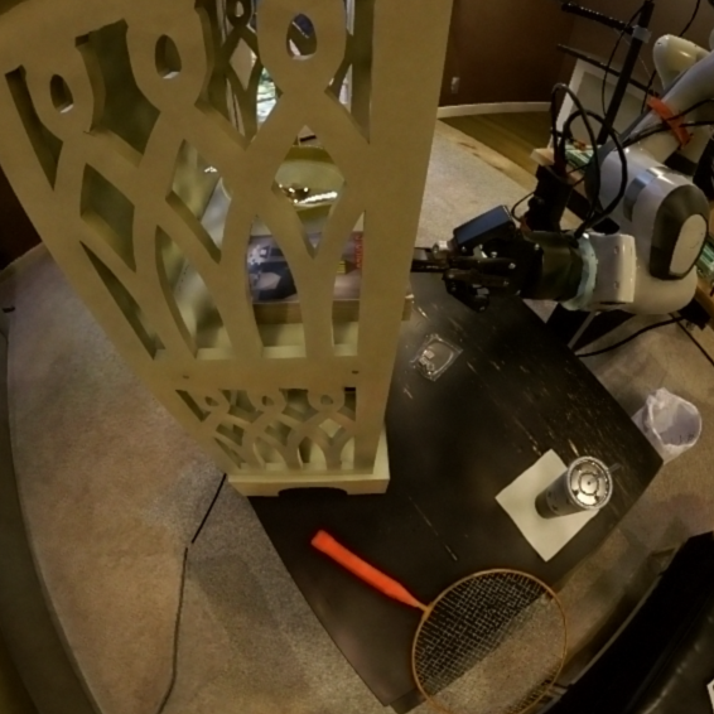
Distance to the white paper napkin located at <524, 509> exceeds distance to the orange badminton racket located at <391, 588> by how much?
~3.7 inches
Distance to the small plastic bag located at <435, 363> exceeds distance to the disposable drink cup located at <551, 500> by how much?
~8.8 inches
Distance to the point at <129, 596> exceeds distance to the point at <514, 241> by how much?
~19.1 inches
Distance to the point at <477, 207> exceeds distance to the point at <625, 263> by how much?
~62.0 inches
